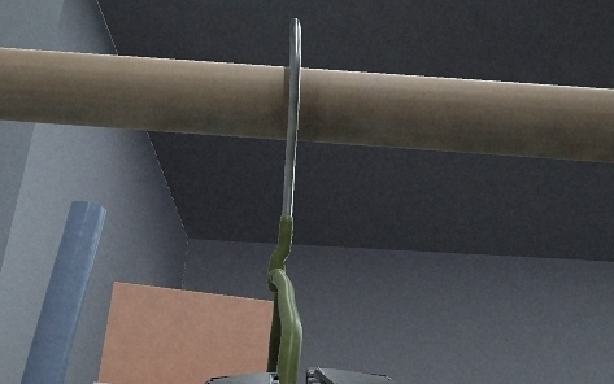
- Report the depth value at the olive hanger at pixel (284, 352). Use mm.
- approximately 141 mm
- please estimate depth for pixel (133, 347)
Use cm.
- approximately 169.8 cm
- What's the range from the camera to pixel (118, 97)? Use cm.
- approximately 24.0 cm
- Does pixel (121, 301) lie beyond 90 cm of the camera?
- yes
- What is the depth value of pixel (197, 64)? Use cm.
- approximately 24.6 cm
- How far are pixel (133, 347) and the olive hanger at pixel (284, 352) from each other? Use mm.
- approximately 1640 mm
